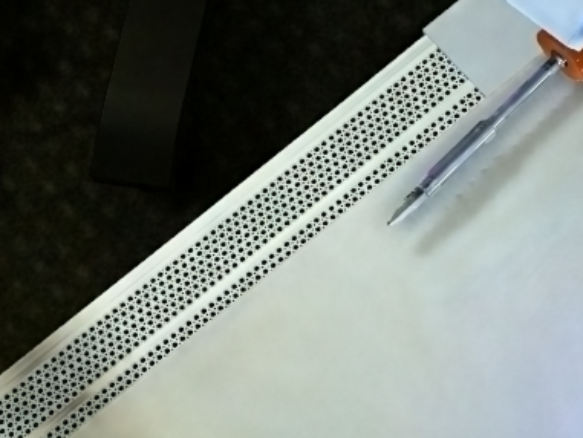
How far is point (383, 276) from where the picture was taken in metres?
0.91

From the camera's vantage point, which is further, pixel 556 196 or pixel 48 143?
pixel 48 143

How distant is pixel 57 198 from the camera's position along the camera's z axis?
70.61 inches

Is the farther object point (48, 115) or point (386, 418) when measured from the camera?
point (48, 115)

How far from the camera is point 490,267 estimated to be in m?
0.90

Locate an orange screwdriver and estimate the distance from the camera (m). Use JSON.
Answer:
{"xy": [453, 161], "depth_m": 0.899}

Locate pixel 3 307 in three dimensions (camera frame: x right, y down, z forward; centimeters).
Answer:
(-24.3, 7.4, 176.7)

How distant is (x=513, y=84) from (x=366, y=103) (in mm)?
198

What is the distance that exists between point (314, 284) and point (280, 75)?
2.975ft

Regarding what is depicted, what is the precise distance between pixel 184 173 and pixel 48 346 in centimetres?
70.1

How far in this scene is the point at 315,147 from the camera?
111.3cm

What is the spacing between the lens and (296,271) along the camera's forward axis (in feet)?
2.99

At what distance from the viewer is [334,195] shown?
3.612 ft

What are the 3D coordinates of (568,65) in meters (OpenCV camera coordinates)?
(0.122, -0.068, 0.910)

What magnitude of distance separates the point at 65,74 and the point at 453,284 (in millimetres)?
982

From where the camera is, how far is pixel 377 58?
5.890ft

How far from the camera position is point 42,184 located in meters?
1.80

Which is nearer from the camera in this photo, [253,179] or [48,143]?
[253,179]
